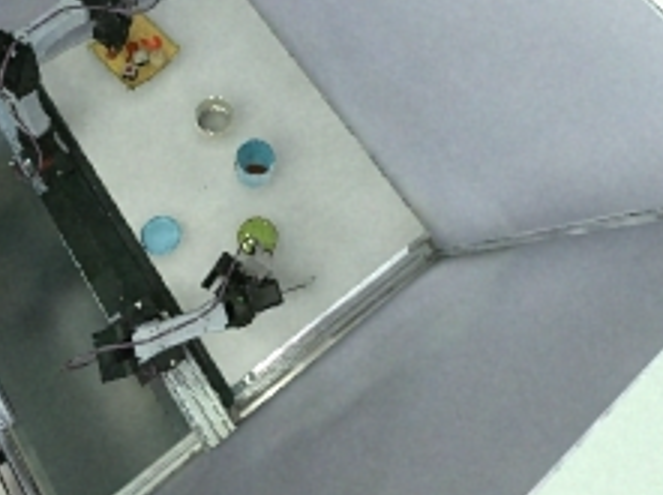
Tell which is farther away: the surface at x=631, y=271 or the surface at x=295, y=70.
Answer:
the surface at x=295, y=70
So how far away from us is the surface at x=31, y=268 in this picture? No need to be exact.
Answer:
1.3 m
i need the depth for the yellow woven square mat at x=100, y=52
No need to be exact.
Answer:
1.4 m
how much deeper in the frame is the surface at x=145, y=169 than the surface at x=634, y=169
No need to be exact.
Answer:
0.6 m
